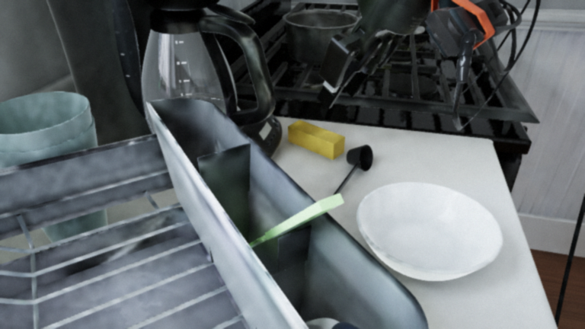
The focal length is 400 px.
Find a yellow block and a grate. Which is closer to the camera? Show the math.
Yellow block: at (305, 131), depth: about 57.4 cm
Grate: at (350, 100), depth: about 65.2 cm
Compare the depths: 57.4 < 65.2
Answer: yellow block
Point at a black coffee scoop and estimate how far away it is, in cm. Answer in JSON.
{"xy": [360, 161], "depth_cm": 54.8}
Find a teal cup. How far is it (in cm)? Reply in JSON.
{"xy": [36, 119], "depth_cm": 38.9}
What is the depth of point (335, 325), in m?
0.176
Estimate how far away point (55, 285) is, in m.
0.358
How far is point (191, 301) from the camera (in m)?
0.293
